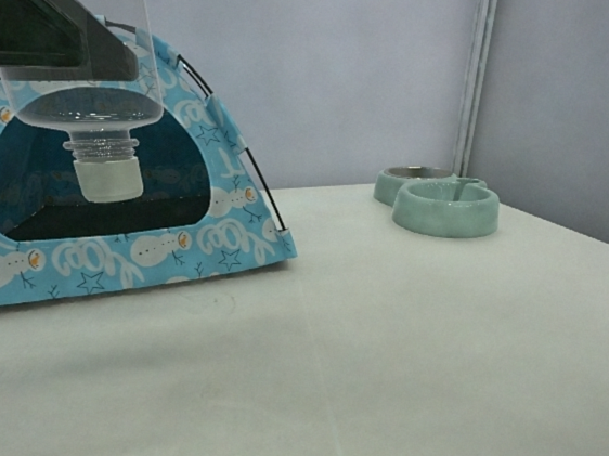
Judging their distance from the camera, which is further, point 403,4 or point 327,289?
point 403,4

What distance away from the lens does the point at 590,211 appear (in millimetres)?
536

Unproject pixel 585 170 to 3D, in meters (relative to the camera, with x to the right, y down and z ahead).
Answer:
(0.454, -0.089, 0.543)

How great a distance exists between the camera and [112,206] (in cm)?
62.5

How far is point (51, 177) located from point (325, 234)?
0.493 metres

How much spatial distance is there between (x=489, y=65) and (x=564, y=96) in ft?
0.728

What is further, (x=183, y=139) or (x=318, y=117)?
(x=318, y=117)

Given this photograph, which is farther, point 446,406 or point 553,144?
point 553,144

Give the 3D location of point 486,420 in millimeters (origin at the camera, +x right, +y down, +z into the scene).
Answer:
(111, 119, 192)

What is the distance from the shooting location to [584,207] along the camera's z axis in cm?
54.5

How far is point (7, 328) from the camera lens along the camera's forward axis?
11.54 inches

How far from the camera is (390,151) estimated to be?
0.819m

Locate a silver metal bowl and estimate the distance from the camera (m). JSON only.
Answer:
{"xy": [438, 174], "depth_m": 0.696}

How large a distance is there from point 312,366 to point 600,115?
1.944ft

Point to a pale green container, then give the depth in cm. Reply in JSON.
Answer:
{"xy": [477, 204], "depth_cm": 46.4}

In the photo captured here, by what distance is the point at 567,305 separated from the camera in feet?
1.005

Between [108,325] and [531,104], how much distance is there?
0.768 meters

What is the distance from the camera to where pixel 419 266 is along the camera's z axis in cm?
39.0

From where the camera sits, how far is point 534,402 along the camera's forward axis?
20.4 cm
